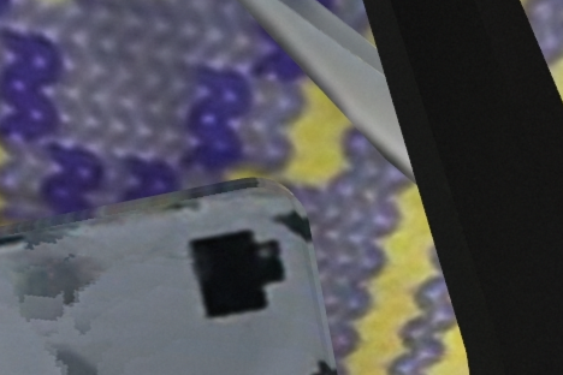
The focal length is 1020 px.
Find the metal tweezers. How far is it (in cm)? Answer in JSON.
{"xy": [280, 12], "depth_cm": 15.8}
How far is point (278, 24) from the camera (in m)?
0.16
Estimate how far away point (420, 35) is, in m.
0.02
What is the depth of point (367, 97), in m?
0.17
